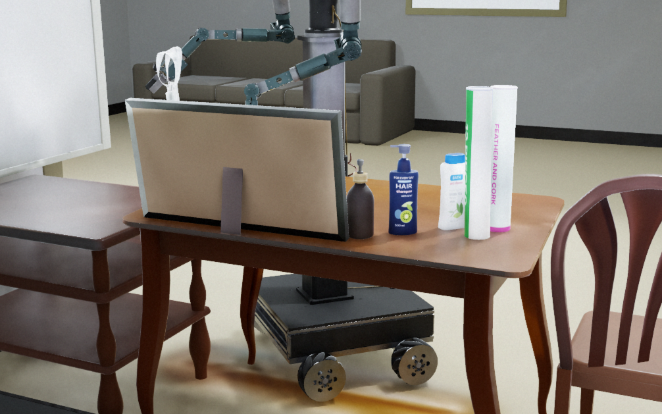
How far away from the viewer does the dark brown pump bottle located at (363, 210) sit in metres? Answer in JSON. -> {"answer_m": 2.32}
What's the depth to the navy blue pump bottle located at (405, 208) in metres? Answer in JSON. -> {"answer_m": 2.36}
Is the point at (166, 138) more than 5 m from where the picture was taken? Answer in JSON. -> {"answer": false}
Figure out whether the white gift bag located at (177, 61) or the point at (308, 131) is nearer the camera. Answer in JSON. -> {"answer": "point at (308, 131)"}
